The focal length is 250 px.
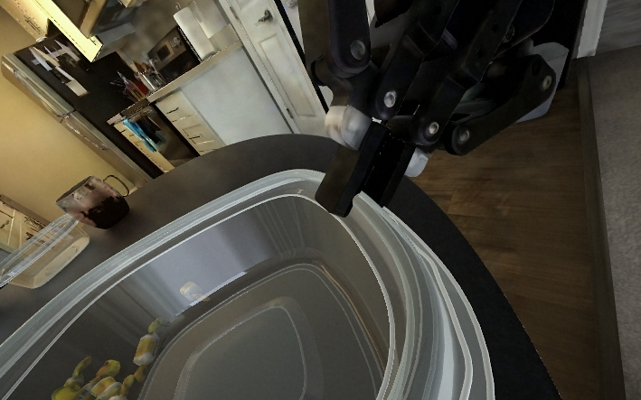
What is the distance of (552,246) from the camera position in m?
0.82

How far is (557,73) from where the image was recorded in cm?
108.6

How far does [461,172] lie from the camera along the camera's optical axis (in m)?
1.21

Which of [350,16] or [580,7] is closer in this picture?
[350,16]

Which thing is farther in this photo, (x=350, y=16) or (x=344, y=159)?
(x=344, y=159)

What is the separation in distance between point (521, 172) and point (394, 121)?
4.195ft

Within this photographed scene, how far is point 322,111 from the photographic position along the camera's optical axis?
177.6 cm

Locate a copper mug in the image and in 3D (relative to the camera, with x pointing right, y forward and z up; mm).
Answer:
[91, 200], at (-478, 511, -2)

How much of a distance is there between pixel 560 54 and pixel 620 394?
128.0 centimetres

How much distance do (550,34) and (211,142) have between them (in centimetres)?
204.2

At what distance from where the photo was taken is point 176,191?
0.53 m

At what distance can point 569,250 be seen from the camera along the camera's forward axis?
792 mm

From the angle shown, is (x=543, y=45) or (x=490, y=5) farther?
(x=543, y=45)

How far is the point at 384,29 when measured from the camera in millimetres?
92

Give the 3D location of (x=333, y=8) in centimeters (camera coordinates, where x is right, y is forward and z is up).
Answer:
(0.3, 7.0, 5.4)

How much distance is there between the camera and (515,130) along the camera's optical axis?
1.25m

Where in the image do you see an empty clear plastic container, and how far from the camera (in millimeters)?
(32, 255), 457 millimeters

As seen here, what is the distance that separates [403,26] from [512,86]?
61mm

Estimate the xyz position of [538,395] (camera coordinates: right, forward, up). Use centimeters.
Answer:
(10.0, 11.2, -9.0)
